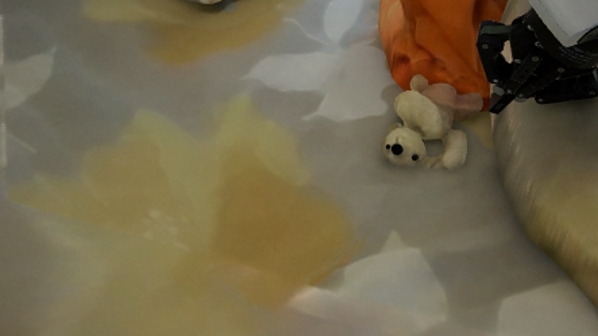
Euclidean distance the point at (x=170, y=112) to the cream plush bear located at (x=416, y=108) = 315 mm.
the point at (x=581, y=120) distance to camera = 493 mm.
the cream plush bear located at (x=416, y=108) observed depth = 681 mm.
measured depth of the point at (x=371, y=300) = 531 mm.
